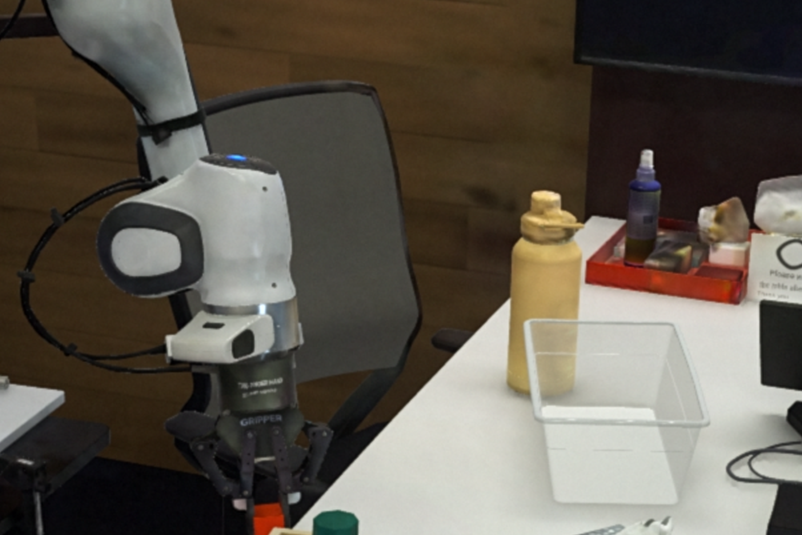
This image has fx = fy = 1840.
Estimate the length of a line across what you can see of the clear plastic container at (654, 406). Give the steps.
True size ≈ 20.1 cm
Opposite edges: (532, 411), (707, 411)
Size in pixels = 707 - 532 = 175 px
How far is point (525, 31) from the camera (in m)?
3.369
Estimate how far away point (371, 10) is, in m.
3.448
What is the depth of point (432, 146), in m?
3.513
